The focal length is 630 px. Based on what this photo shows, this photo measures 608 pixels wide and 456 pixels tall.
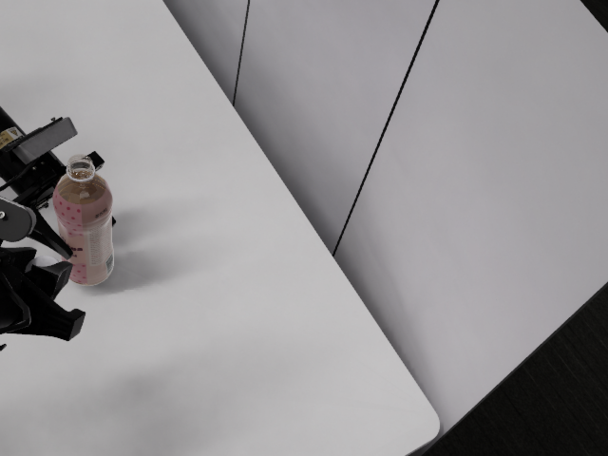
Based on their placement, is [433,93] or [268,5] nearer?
[433,93]

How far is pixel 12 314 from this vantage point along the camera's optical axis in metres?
0.497

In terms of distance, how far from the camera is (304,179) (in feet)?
3.885

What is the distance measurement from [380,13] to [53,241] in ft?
1.688

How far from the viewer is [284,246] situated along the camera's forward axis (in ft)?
3.237

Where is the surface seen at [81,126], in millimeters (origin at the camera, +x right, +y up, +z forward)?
(-365, 166, 1051)

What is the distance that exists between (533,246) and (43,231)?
0.560 meters

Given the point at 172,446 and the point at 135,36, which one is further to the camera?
the point at 135,36

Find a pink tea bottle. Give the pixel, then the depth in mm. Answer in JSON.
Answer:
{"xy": [84, 196], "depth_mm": 714}

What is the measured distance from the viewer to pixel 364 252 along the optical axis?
3.444 feet

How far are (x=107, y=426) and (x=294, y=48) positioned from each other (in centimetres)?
65.7

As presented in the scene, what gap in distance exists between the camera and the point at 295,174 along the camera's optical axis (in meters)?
1.207

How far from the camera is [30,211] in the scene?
1.545ft

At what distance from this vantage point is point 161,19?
126.0 centimetres

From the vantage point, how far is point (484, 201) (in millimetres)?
718

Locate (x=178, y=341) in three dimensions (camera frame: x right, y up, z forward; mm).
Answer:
(-169, -152, 857)

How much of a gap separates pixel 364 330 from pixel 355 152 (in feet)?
0.933

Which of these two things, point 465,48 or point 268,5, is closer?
point 465,48
